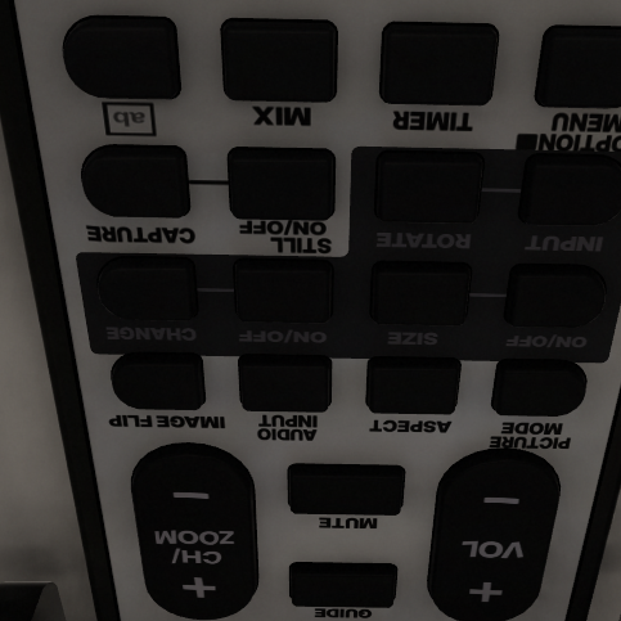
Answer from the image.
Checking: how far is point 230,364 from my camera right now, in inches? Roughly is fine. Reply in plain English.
Depth: 3 inches.
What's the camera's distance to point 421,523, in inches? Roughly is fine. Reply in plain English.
I'd estimate 3 inches.
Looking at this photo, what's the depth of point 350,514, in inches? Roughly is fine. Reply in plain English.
About 3 inches from the camera.
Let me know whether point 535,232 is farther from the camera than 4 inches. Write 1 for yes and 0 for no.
0
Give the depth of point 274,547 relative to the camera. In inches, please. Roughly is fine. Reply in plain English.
3 inches, roughly.
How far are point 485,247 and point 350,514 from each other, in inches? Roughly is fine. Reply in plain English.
roughly 1 inch
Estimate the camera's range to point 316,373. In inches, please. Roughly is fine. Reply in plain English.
Roughly 3 inches.
